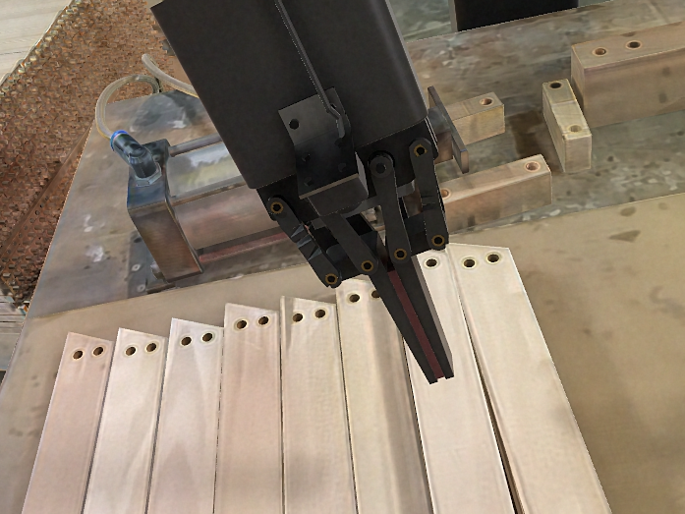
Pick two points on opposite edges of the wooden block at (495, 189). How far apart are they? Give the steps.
Actual size ≈ 4.2 cm
Edge pixels: (490, 169), (503, 217)
Size in the image = √((503 - 490)² + (217 - 169)²) = 50 px
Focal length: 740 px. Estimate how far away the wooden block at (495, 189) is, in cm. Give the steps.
Depth = focal length × actual size / size in the image = 740 × 4.2 / 50 = 62.2 cm
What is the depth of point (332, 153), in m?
0.317
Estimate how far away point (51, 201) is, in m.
1.534
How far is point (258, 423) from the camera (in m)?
0.497
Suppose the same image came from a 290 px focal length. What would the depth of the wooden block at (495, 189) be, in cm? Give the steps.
Depth = focal length × actual size / size in the image = 290 × 4.2 / 50 = 24.4 cm
